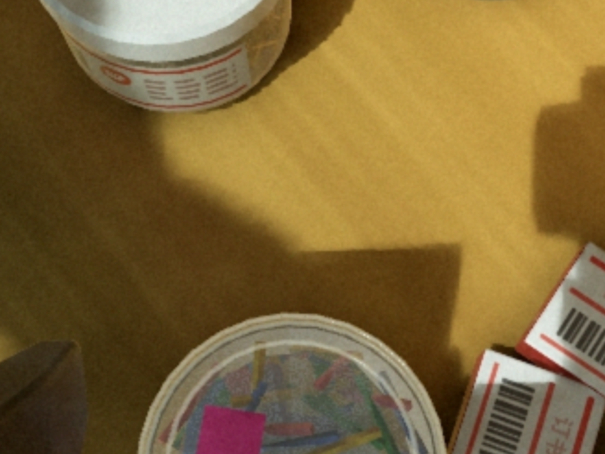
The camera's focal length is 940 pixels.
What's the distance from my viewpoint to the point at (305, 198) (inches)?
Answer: Approximately 8.8 inches.
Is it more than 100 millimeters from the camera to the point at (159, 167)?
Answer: Yes.
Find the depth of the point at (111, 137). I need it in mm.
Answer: About 229 millimeters from the camera.
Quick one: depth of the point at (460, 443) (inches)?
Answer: Roughly 7.8 inches from the viewpoint.
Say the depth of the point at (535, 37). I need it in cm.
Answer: Close to 23.6 centimeters.
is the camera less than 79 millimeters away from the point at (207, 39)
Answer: No.
